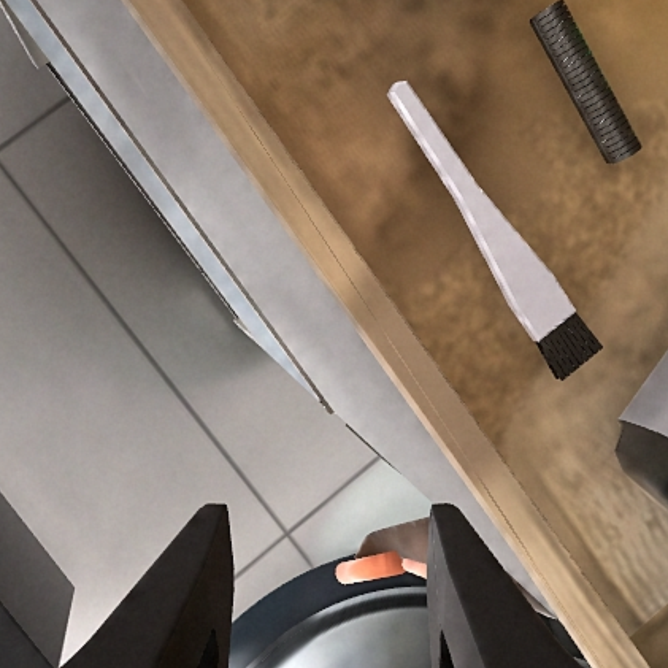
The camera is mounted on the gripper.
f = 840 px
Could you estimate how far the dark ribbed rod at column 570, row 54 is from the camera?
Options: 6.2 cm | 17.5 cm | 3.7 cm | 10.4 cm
17.5 cm
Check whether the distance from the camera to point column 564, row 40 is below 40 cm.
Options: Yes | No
Yes
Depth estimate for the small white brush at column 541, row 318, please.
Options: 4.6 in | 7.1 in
7.1 in
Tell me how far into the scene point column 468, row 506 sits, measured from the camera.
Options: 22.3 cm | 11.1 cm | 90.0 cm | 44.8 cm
22.3 cm
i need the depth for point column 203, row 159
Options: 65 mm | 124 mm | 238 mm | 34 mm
238 mm
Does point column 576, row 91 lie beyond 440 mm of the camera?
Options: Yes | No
No
